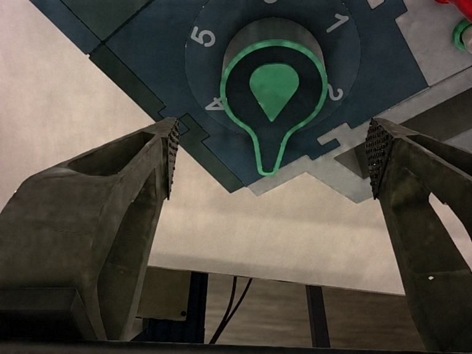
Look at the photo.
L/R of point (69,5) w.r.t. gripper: left
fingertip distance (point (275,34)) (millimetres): 35
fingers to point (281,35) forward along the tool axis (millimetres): 21
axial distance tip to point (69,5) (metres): 0.038
